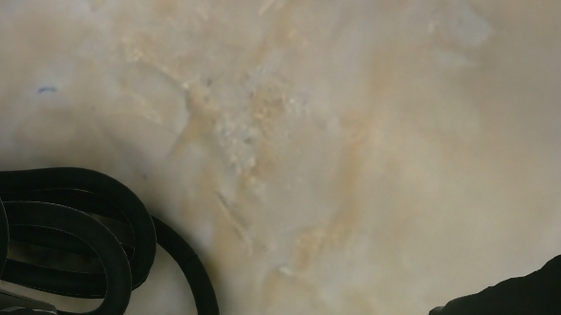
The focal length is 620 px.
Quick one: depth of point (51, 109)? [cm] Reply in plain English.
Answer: The estimated depth of point (51, 109) from the camera is 22.6 centimeters.
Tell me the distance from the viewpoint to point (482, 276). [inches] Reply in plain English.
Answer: The range from the camera to point (482, 276) is 8.0 inches.
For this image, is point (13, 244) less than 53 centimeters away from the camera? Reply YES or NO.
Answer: YES.
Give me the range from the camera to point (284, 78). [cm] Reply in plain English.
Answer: The camera sees point (284, 78) at a depth of 21.9 centimeters.
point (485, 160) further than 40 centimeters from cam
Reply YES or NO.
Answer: NO.
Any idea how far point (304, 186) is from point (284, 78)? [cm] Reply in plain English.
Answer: In the real scene, point (304, 186) and point (284, 78) are separated by 3.9 centimeters, point to point.
